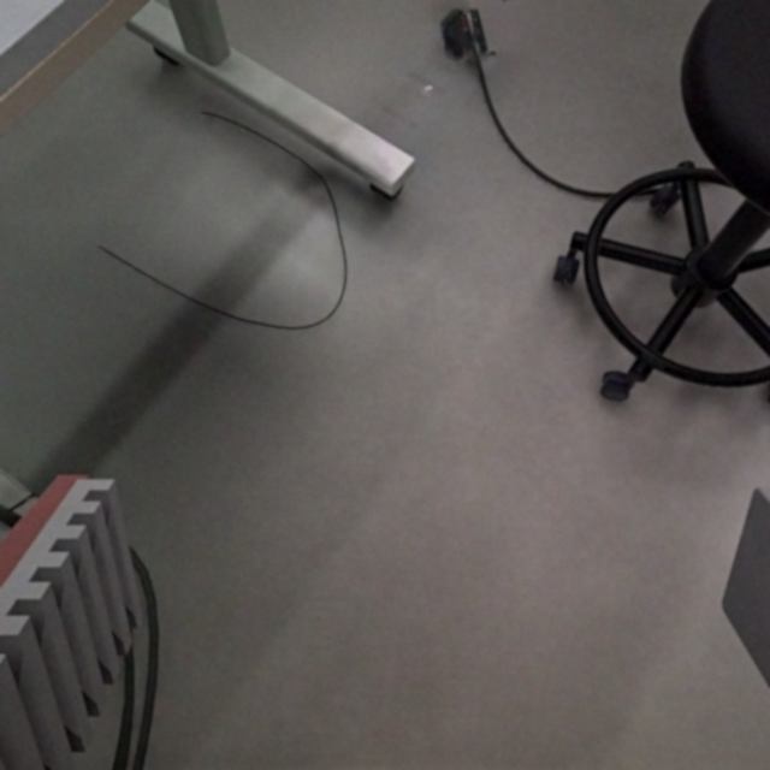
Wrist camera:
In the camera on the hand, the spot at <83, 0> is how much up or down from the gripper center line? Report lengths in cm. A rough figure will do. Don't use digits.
Up: seven centimetres.
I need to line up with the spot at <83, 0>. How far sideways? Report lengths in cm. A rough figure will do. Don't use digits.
Left: seventeen centimetres.
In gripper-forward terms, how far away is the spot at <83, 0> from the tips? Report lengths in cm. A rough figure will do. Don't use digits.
Thirty-seven centimetres.
